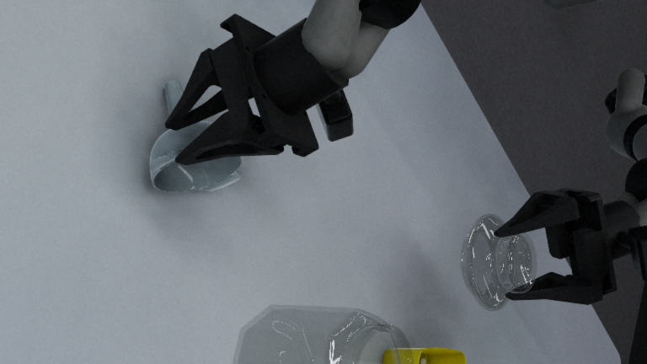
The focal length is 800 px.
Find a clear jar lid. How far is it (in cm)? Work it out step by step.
Location: (505, 259)
Edges: (473, 225), (519, 293)
Span in pixels = √((519 - 473)² + (293 - 225)²) = 82 px
True span ≈ 7.9 cm
Distance = focal length × true span / span in pixels = 800 × 7.9 / 82 = 77.1 cm
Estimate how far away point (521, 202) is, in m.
1.239
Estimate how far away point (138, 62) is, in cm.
68.6
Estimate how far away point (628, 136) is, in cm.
100.0
